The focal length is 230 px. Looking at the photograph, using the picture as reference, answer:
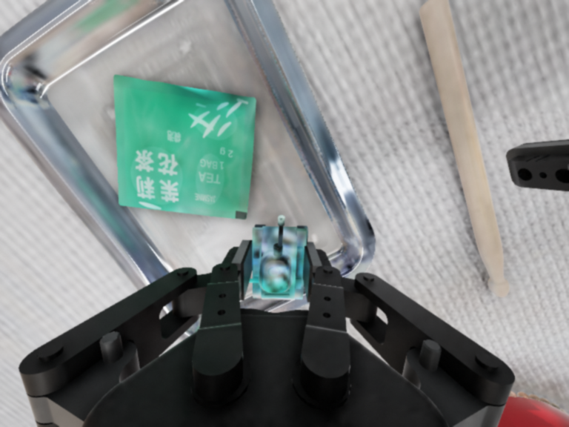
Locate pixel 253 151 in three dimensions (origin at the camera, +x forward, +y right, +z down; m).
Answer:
(0.171, -0.023, -0.046)

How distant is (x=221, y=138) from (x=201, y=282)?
4.15 inches

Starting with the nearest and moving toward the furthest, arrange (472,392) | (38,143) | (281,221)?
(472,392) < (281,221) < (38,143)

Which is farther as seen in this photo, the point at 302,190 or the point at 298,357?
the point at 302,190

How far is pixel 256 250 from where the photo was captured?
143mm

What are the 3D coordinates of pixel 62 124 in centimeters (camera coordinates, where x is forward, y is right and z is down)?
(16.9, -16.3, -6.5)

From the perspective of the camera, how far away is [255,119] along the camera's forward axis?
0.170 metres

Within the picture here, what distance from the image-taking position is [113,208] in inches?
7.11

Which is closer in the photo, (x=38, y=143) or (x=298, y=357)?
(x=298, y=357)

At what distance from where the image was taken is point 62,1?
0.135m

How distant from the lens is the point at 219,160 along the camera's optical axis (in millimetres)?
170

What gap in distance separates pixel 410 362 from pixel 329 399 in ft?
0.120

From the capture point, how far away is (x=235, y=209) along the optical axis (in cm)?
18.3

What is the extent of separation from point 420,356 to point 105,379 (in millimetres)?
93

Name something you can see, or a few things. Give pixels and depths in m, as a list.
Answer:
- small teal toy tank (285, 276): 0.136 m
- wooden drumstick (441, 27): 0.145 m
- large green packet (181, 150): 0.168 m

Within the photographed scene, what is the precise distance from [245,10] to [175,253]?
18.3 centimetres

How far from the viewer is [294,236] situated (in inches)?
5.66

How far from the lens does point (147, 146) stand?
0.547ft
